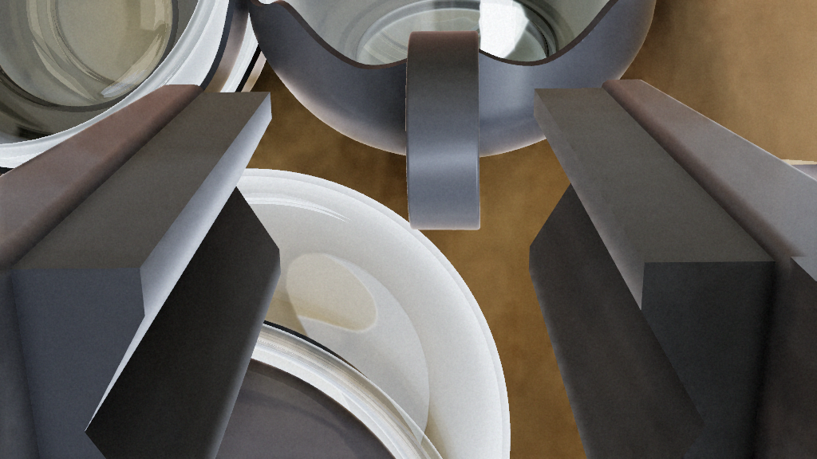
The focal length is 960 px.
Q1. To aim at point (502, 362), where should the TCP go, across and up or down in inches?
A1. right 1.0 inches, down 3.4 inches

Q2. From what the wrist cam shows, up or down to be dead-on point (525, 373)?
A2. down

Q3. Estimate how far point (750, 60) sits to the left or right of the gripper tips. (in inches)
A3. right 2.1 inches

Q4. Along the approach axis only, how far from the fingertips to point (750, 60) in inches?
A4. about 1.7 inches

